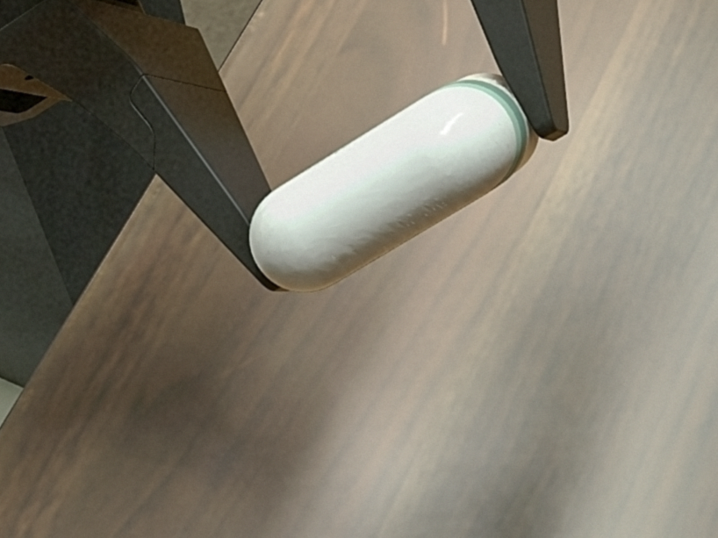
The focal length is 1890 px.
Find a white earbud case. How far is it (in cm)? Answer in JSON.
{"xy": [374, 206], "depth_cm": 35.0}
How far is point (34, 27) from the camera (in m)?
0.38
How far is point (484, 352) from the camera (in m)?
0.53
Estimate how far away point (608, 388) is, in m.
0.52
